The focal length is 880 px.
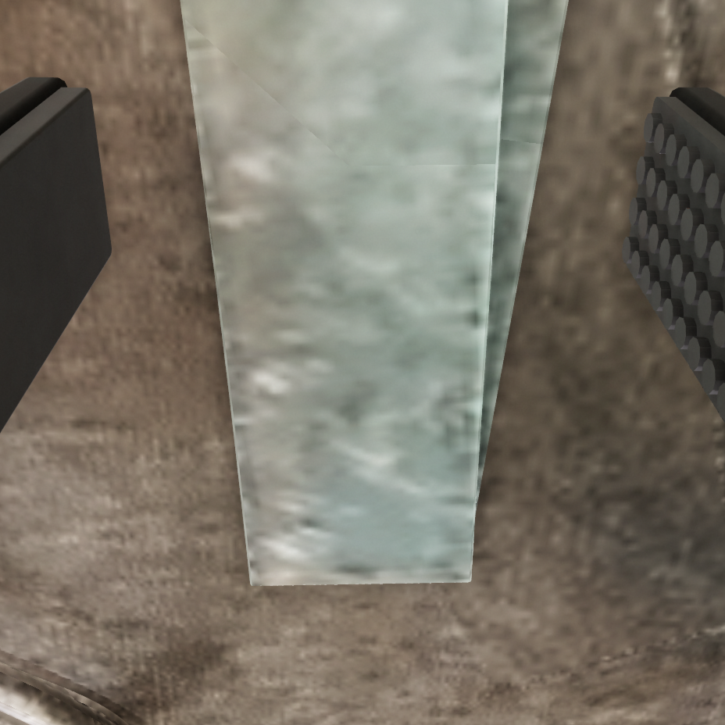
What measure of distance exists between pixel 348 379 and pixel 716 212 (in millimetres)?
67

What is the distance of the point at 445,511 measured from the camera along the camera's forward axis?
0.148 meters

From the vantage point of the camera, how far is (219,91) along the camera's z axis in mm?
113

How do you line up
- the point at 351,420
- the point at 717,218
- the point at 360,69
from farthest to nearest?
1. the point at 351,420
2. the point at 360,69
3. the point at 717,218

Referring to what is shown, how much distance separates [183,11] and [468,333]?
0.194 feet

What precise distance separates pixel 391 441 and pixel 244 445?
0.024 meters

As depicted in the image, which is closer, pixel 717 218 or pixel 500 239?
pixel 717 218

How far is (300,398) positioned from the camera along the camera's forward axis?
0.137 m

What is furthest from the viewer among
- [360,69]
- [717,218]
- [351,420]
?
[351,420]

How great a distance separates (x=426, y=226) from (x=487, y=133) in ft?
0.050

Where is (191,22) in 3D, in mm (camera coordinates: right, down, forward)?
(-21, -42, 109)

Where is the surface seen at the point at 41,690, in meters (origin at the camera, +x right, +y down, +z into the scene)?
(-0.056, 0.057, 0.154)

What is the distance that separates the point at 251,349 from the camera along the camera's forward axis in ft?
0.437

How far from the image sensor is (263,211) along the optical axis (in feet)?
0.400

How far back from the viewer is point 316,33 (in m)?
0.110

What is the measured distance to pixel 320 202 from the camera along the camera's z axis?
0.121 metres

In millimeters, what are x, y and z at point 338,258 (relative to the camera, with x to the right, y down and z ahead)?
(-3, -15, 125)

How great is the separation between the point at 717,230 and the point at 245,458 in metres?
0.086

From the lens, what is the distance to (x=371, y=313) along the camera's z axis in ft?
0.425

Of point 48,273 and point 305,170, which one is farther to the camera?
point 305,170

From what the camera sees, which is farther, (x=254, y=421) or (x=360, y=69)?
(x=254, y=421)

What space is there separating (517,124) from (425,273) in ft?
0.078

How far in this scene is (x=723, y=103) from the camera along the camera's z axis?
0.297 feet
